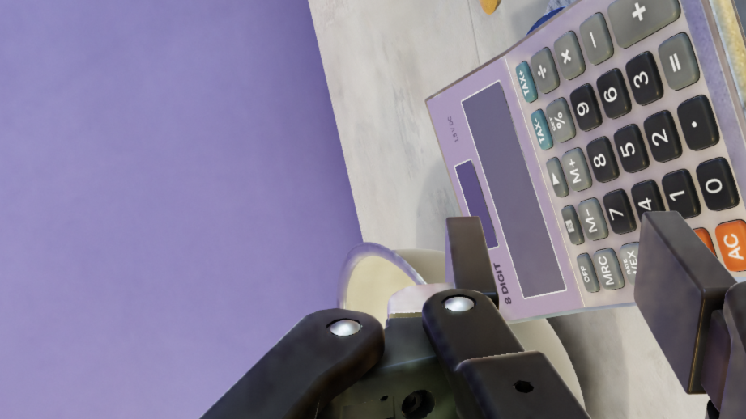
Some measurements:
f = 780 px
Question: fingers -> pixel <621, 0>: lateral, vertical, depth? No need to be exact. Tell me briefly.
Answer: 1 inch to the right, 2 inches up and 3 inches forward.

Question: What up/down adjustment of the end effector, in its own frame, centers it on pixel <385, 310>? No need to be exact. Answer in a sentence.
Answer: That's 6 inches down, gripper frame.

Question: Relative to where the hand is now, is pixel <207, 207> left or right? Tell me briefly.
Answer: Left, as far as I can tell.

Question: How far ahead, along the approach direction, is pixel <385, 310> from the gripper fingers? No need to be exact. Tell me briefly.
Answer: About 10 inches.

Question: Can you tell how far pixel <207, 207> is from the camera? No need to be exact. Answer in a sentence.
Answer: Pixel <207, 207> sits about 23 inches away.

Question: Is the tool tip left of pixel <385, 310>? Return a boolean.
Answer: false

